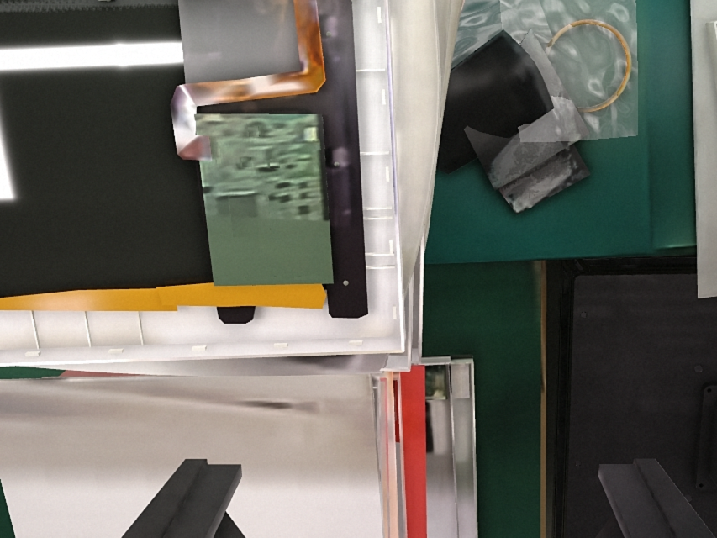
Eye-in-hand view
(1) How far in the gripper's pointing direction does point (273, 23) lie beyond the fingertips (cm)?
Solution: 25.7cm forward.
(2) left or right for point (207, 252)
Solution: Left, that's it.
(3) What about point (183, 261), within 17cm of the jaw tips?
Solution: No
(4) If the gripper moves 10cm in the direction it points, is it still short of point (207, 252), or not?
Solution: Yes
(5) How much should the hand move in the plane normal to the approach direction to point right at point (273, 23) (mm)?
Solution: The gripper should go 81mm left and 119mm up.
